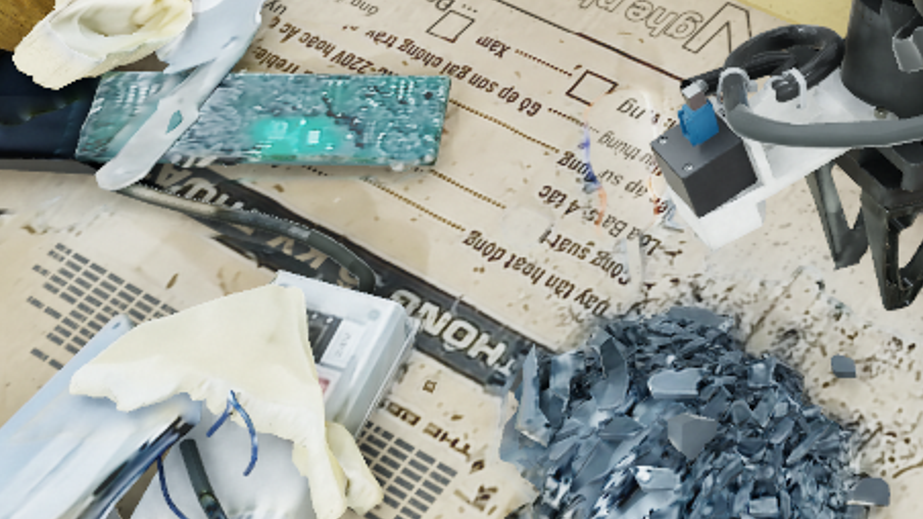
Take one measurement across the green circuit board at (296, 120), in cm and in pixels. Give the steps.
True size ≈ 14.1 cm
Edges: (200, 119), (444, 123)
Size in the image = √((444 − 200)² + (123 − 119)²) = 244 px
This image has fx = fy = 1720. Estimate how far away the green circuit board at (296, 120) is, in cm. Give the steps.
Depth = focal length × true size ÷ size in the image = 1720 × 14.1 ÷ 244 = 99.4 cm
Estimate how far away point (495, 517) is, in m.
0.83
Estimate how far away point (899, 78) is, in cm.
69.3
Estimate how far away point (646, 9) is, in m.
1.03
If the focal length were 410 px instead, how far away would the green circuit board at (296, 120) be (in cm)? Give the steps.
Depth = focal length × true size ÷ size in the image = 410 × 14.1 ÷ 244 = 23.7 cm
